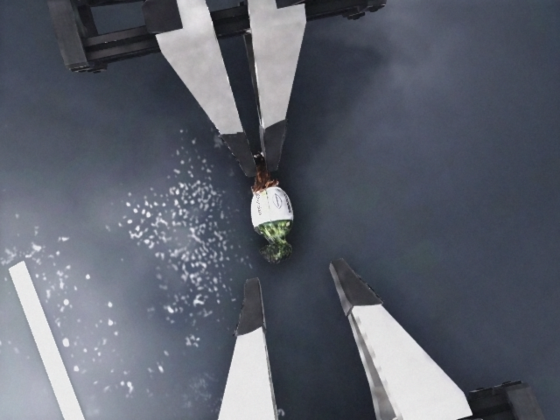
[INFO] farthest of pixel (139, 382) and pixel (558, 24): pixel (558, 24)
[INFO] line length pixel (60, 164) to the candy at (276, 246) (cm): 13.9
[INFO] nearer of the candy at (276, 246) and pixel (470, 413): pixel (470, 413)
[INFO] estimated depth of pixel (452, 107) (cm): 29.2
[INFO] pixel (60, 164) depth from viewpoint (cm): 27.8
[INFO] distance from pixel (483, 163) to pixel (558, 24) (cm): 11.3
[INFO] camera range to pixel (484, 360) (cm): 25.5
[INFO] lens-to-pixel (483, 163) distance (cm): 28.4
